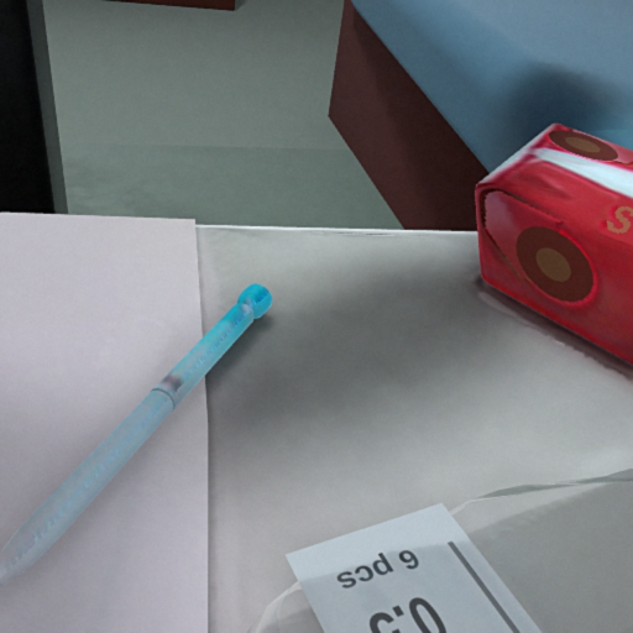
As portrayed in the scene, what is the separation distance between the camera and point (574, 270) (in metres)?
0.29

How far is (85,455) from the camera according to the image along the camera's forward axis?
0.21 meters

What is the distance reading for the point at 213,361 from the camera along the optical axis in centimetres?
24.8

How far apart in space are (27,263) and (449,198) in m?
0.93

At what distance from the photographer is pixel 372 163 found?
1476 mm

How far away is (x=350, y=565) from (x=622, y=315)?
0.19 m

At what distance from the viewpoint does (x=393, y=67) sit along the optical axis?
1.33 m

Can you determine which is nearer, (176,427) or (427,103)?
(176,427)

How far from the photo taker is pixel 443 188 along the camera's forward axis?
3.755 ft

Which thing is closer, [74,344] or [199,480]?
[199,480]

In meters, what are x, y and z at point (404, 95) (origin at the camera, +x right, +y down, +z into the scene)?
(0.177, -0.443, 1.286)

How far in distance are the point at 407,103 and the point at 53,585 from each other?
1.23 metres

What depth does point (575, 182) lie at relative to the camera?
0.30m

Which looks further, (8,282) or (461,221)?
(461,221)

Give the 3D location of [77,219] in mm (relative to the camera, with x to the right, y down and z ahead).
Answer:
(-124, -50, 331)

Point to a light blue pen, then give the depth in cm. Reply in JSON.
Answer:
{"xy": [94, 470], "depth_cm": 19.7}

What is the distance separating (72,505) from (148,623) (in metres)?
0.04

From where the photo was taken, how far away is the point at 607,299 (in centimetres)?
28.3
